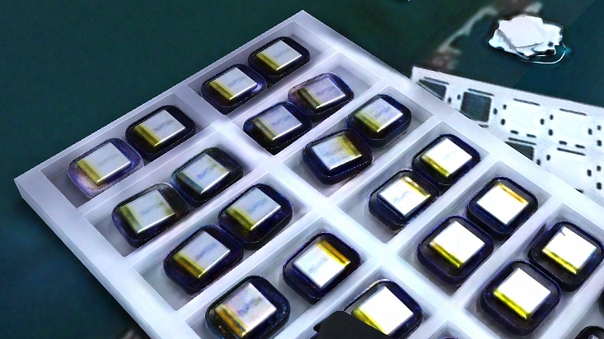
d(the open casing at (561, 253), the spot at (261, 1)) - 361 millimeters
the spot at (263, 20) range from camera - 636 millimeters
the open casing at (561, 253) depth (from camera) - 451 millimeters
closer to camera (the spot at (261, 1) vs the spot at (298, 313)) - the spot at (298, 313)
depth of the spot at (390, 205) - 474 millimeters
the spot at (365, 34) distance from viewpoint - 627 millimeters
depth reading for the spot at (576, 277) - 445 millimeters
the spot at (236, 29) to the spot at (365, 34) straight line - 117 millimeters
